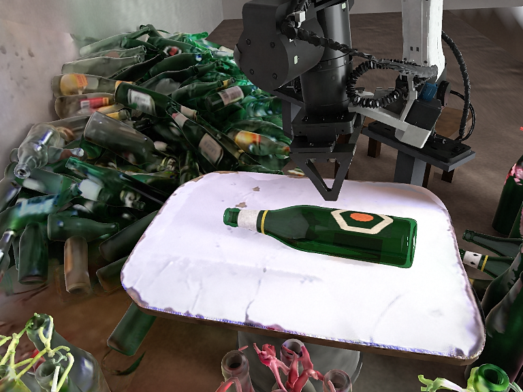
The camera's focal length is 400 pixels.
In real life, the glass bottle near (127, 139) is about 25 cm long.
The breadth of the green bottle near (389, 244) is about 6 cm.
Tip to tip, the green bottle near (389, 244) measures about 27 cm.
